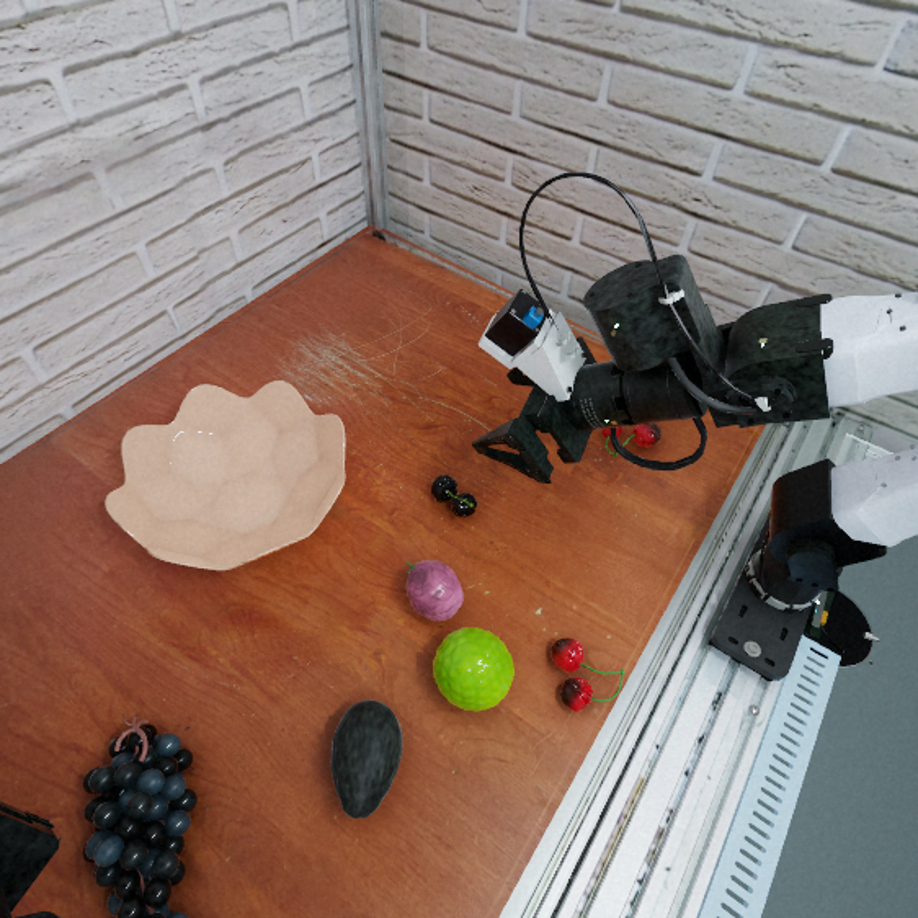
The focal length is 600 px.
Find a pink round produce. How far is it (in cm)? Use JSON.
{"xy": [432, 582], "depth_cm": 57.0}
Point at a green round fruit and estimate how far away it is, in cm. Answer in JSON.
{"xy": [481, 683], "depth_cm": 50.6}
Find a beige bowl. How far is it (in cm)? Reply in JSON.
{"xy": [214, 459], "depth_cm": 70.0}
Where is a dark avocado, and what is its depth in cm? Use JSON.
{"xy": [358, 788], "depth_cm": 46.1}
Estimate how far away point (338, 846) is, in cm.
48.5
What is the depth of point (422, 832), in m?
0.493
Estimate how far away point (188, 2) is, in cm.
64.2
